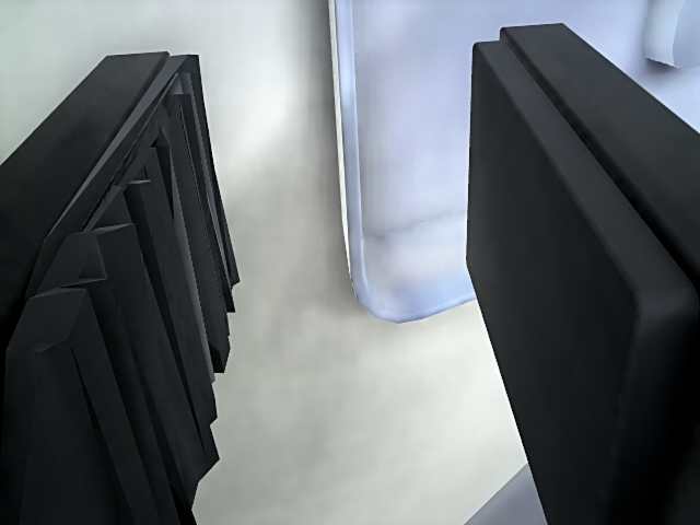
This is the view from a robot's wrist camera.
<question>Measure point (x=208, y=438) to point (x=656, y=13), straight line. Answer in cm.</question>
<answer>about 11.8 cm</answer>
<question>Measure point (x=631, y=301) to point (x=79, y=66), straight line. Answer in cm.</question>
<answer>about 8.3 cm</answer>
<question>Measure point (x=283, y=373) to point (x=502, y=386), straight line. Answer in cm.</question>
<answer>about 6.2 cm</answer>
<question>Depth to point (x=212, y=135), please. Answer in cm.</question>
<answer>about 10.8 cm</answer>
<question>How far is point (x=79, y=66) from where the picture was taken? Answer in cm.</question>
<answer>about 9.5 cm</answer>
